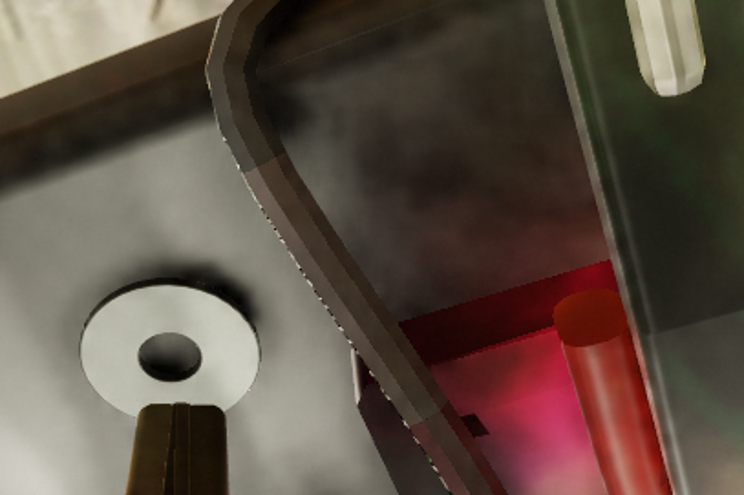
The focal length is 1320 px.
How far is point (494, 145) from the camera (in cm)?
16.3
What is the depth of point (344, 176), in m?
0.166
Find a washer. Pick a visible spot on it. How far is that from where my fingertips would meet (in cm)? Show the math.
Where the fingertips would meet: pixel (183, 469), depth ≈ 17.0 cm
Washer: pixel (165, 309), depth ≈ 17.6 cm
Ahead = object depth - fingertip depth = 17.6 - 17.0 = 0.6 cm
Right of the fingertips ≈ -0.3 cm
Down from the fingertips ≈ -2.1 cm
Straight-line distance = √(ahead² + right² + down²) = √(0.6² + (-0.3)² + (-2.1)²) = 2.2 cm
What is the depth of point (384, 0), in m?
0.154
